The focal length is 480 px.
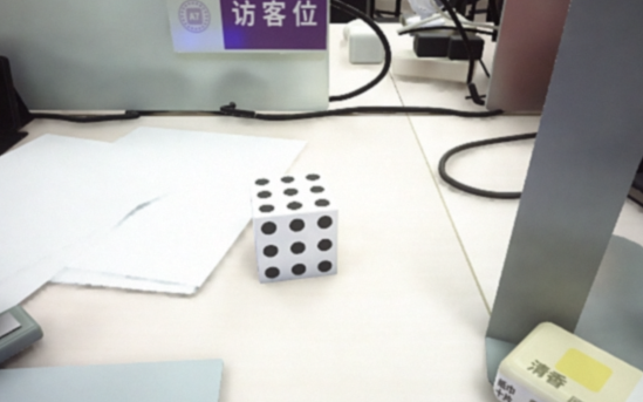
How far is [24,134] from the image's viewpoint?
1.859 feet

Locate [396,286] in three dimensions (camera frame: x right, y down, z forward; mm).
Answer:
(53, 60, 340)

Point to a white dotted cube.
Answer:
(282,232)

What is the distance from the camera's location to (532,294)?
0.271 metres

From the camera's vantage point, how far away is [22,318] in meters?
0.287

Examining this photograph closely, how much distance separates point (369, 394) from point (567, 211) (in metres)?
0.141

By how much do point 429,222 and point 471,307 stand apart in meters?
0.104

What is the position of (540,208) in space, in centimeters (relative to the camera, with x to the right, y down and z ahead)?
(11.1, 0.4, 24.5)

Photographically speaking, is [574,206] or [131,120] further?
[131,120]

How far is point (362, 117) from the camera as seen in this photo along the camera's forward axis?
61.9 centimetres

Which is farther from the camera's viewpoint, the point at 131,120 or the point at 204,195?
the point at 131,120

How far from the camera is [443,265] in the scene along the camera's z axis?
0.360m

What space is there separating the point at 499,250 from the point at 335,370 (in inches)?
6.90

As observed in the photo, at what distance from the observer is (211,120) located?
613mm

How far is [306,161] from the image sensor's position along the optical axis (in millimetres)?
512

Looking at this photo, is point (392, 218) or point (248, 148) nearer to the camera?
point (392, 218)

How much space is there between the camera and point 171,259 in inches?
14.08

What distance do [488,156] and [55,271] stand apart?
0.424 meters
